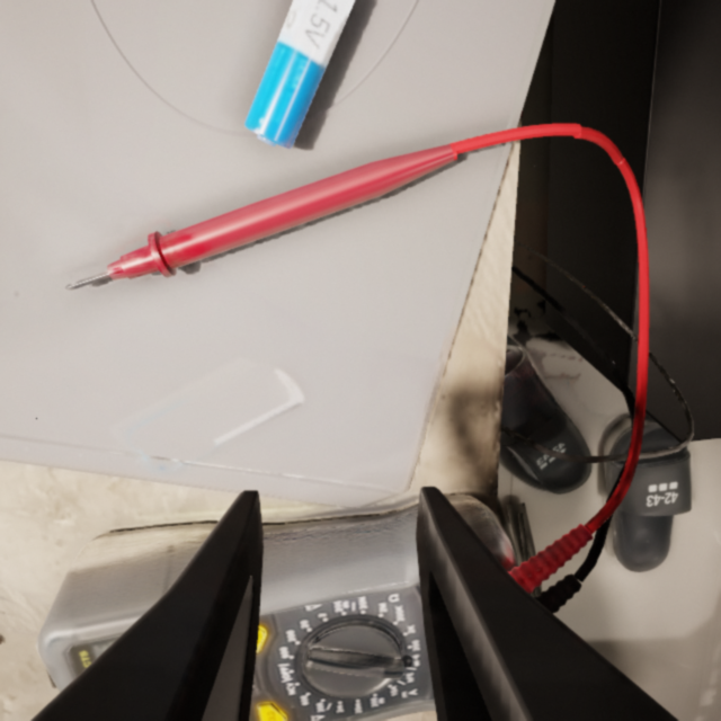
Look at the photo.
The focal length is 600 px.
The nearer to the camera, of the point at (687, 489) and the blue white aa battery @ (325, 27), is the blue white aa battery @ (325, 27).
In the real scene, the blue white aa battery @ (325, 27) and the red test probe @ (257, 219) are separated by 50mm, point to point.
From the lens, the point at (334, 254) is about 182mm away.
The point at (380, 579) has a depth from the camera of 185mm.
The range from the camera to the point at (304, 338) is 191mm.
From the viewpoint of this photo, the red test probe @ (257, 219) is 164mm away.
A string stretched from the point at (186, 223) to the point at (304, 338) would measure 50mm.
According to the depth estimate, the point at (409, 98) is 167mm from the camera.
